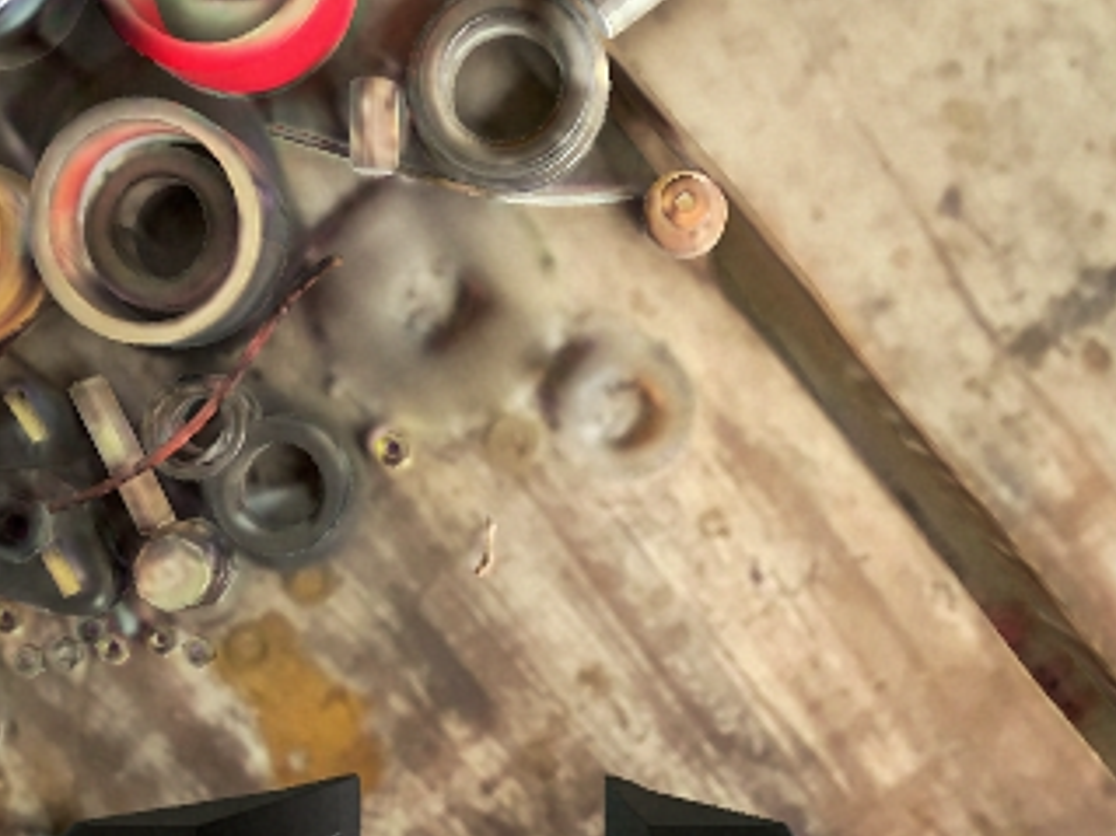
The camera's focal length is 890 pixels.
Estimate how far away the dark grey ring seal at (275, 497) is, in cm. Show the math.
Real span ≈ 3.3 cm
Edge pixels: (238, 545), (330, 430)
Apparent span = √((330 - 238)² + (545 - 430)²) = 147 px
Distance from the camera = focal length × real span / apparent span = 890 × 3.3 / 147 = 20.0 cm
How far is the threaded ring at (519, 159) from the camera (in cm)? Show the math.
Real span ≈ 4.2 cm
Edge pixels: (405, 85), (607, 85)
Apparent span = 607 - 405 = 202 px
Distance from the camera = focal length × real span / apparent span = 890 × 4.2 / 202 = 18.5 cm
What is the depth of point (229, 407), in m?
0.195
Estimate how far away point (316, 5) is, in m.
0.177
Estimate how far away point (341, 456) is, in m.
0.197
